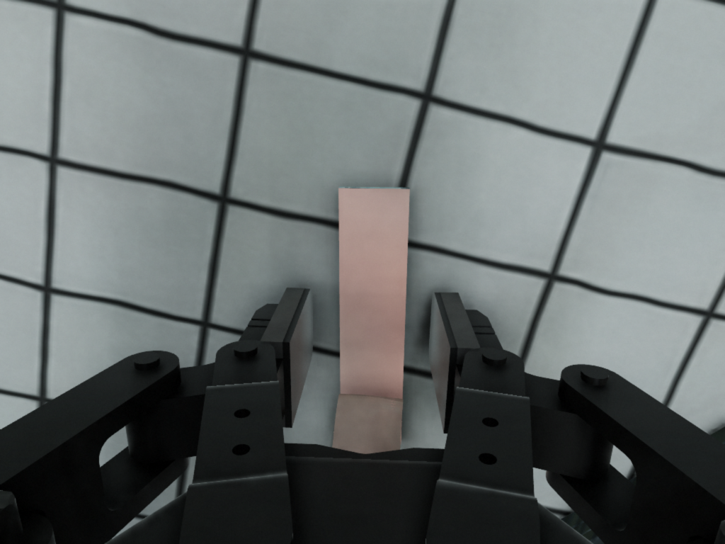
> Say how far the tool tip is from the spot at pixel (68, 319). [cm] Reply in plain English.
My estimate: 9.0 centimetres.
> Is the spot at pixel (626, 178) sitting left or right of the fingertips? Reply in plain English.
Right, as far as I can tell.
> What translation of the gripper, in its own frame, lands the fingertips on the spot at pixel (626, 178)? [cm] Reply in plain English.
It's 6.6 centimetres to the right, 4.1 centimetres up and 0.7 centimetres forward in the gripper's frame.
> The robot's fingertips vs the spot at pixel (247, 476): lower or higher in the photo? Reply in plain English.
The robot's fingertips are higher in the photo.
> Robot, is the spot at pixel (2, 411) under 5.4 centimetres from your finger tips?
Nope.
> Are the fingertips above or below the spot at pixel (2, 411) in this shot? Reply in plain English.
In the shot, the fingertips are above the spot at pixel (2, 411).
